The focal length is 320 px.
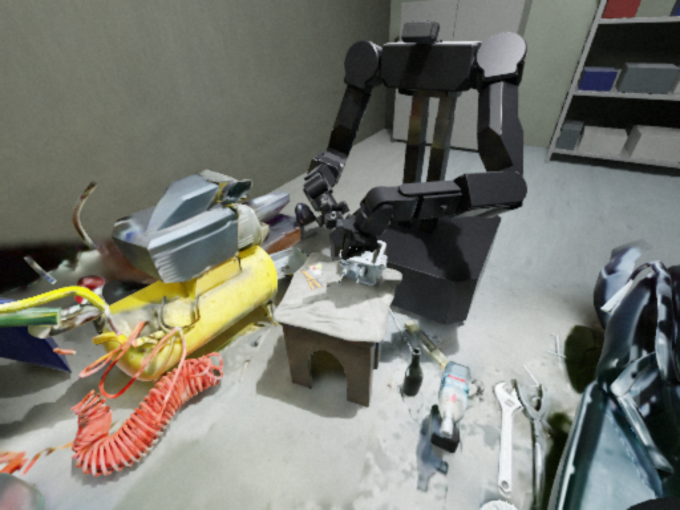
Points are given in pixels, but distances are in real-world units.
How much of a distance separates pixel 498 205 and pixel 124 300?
105.4 cm

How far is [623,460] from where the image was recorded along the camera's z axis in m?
0.52

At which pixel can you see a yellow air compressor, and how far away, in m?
[194,287], 0.959 m

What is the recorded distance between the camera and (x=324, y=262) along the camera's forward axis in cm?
102.1

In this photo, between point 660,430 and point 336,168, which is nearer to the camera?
point 660,430

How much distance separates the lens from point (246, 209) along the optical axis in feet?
3.45

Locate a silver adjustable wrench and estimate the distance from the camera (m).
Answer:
(506, 411), 0.944 m

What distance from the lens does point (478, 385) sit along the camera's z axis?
98.5 cm

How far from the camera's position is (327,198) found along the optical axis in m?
0.92

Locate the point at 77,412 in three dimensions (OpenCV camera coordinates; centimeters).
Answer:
(-67.2, 40.3, 81.6)

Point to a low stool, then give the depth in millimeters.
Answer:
(360,361), 860 millimeters

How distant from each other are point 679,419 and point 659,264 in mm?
285

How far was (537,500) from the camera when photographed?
2.519 ft

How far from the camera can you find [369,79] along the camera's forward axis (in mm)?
1001

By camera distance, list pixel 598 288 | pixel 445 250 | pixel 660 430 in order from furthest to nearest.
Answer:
pixel 445 250
pixel 598 288
pixel 660 430

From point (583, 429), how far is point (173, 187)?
1086 millimetres

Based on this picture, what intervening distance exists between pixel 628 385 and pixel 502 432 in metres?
0.46

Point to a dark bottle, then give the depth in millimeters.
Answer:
(412,372), 939 millimeters

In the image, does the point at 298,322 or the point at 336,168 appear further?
the point at 336,168

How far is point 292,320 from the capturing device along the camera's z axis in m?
0.82

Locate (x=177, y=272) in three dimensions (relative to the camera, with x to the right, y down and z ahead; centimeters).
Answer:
(-45.7, 5.0, 89.4)
